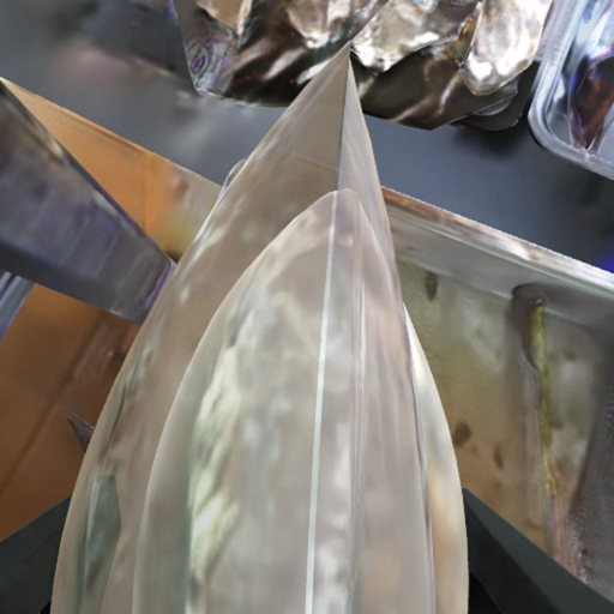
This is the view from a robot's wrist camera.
Which is farther away in this picture, the translucent whitish pouch near <319, 385> or the shiny silvery food near <513, 48>? Reply in plain English.

The shiny silvery food sits farther back.

Tell me the distance from the camera to the point at <34, 162>. Reply in plain English.

0.159 metres or so.

Of the point at <567, 68> and the point at <124, 251>, which is a longer way from the camera? Reply in plain English.

The point at <567, 68> is the farther one.

Please estimate how far the shiny silvery food near <513, 48> lies from the point at <445, 18>. Reply in plain English.

roughly 0.062 metres

Please tell me the depth of the point at <421, 375> as seen from the camera. Reply in plain English.

0.071 metres, roughly.

From this vantage point, how far off is the point at <529, 42>? Reply in plain English.

It's roughly 0.443 metres from the lens.

What distance is the point at <450, 5> from the camera at? Reply in plain English.

Depth: 0.432 metres.

i need the depth for the point at <445, 18>
Reply in plain English.

I'd say 0.437 metres.

